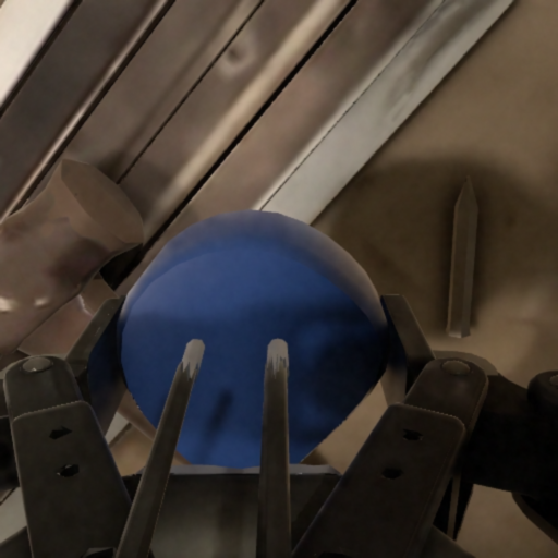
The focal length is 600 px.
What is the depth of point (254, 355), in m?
0.13
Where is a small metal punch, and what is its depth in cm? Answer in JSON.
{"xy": [457, 303], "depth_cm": 24.0}
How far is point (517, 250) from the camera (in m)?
0.24
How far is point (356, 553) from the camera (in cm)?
6.4
